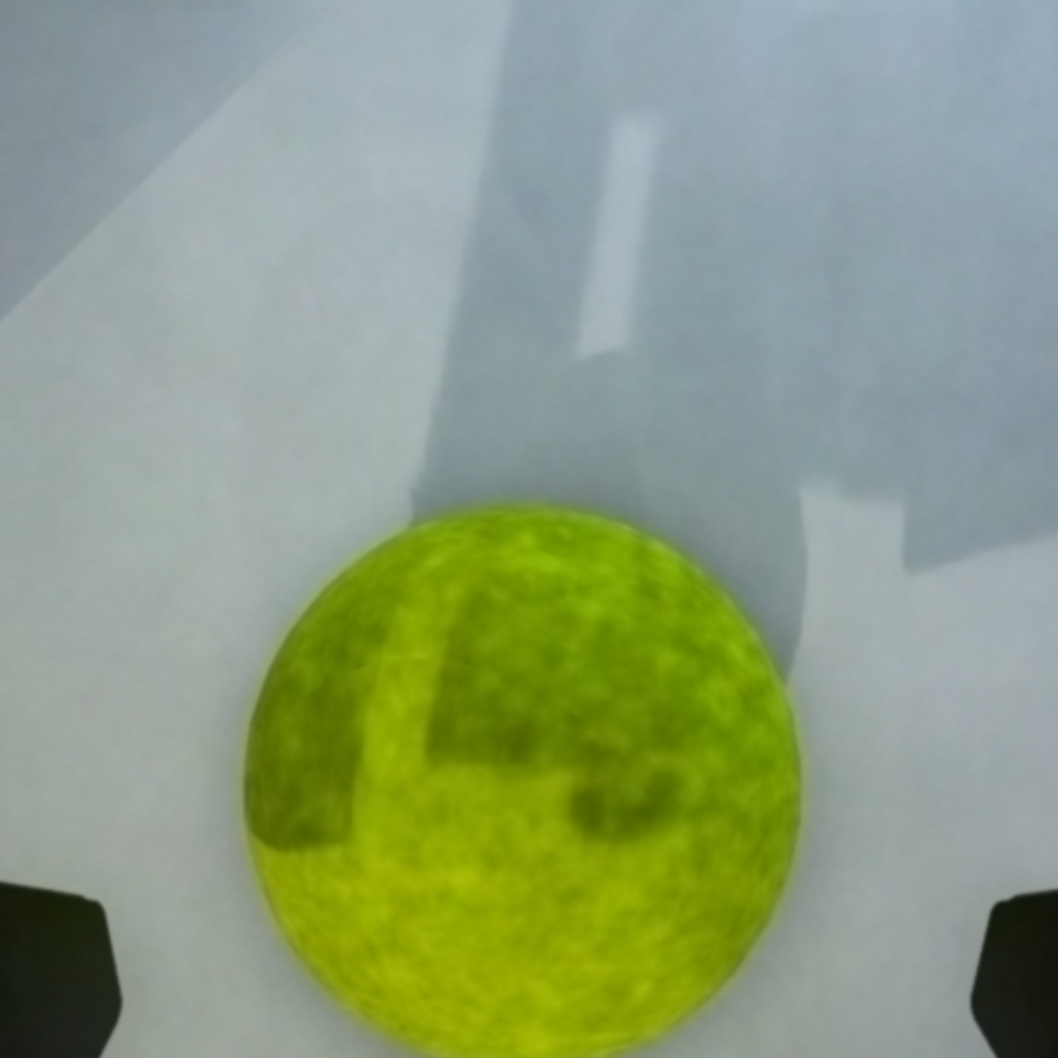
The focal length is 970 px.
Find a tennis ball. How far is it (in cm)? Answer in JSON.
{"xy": [473, 743], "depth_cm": 8.7}
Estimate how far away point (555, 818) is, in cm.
8.6
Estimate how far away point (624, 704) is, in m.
0.089
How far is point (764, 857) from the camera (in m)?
0.097
